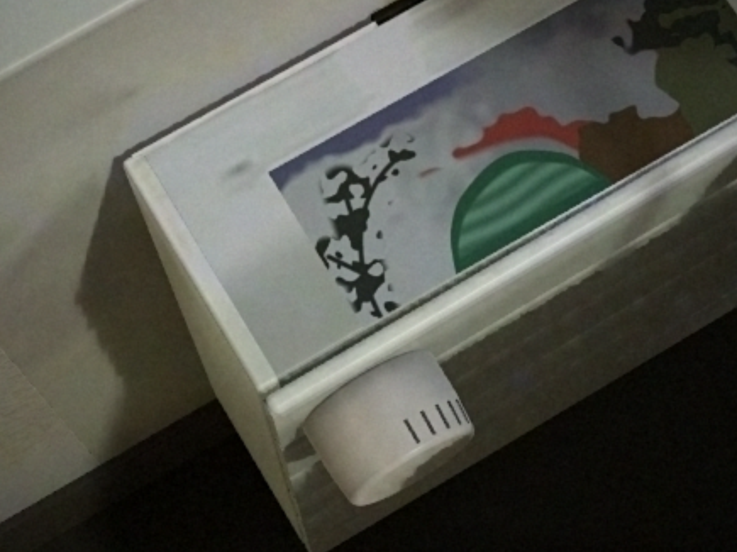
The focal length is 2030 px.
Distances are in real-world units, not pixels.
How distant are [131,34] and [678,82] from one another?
235 millimetres

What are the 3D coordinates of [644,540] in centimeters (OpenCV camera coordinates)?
(19.1, 18.4, 140.5)

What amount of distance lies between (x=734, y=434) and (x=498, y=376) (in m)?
0.462

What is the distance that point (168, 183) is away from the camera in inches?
32.65

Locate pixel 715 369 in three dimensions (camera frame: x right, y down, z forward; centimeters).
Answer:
(24.5, 6.6, 143.5)

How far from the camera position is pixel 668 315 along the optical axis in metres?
1.138

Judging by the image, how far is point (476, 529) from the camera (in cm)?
140.9

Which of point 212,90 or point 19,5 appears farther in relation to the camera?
point 212,90

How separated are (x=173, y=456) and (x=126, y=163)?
1.897ft

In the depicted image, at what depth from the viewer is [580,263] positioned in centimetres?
86.7

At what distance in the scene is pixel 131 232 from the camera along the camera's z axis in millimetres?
940

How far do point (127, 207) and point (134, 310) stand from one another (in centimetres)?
15.8

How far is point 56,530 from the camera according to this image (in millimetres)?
1392

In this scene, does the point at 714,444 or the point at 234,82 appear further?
the point at 714,444

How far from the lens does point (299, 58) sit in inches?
33.65

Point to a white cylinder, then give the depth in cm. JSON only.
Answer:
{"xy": [385, 429], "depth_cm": 81.3}

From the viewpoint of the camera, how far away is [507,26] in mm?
846

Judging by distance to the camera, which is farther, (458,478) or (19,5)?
(458,478)
